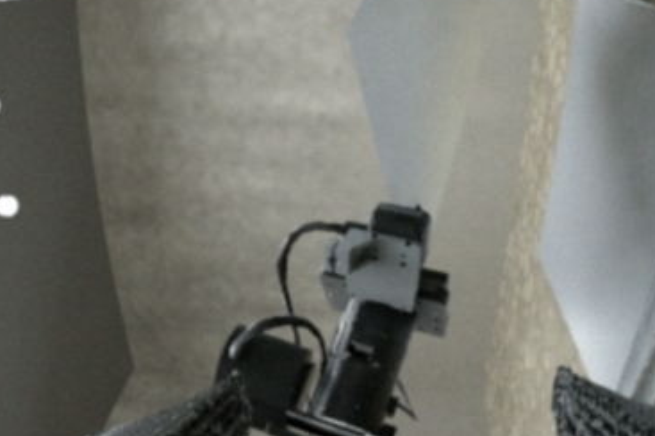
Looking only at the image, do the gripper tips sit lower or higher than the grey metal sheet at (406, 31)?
Lower

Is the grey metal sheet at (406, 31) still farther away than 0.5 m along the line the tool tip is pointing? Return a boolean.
False

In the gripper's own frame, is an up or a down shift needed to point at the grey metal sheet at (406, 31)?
Up

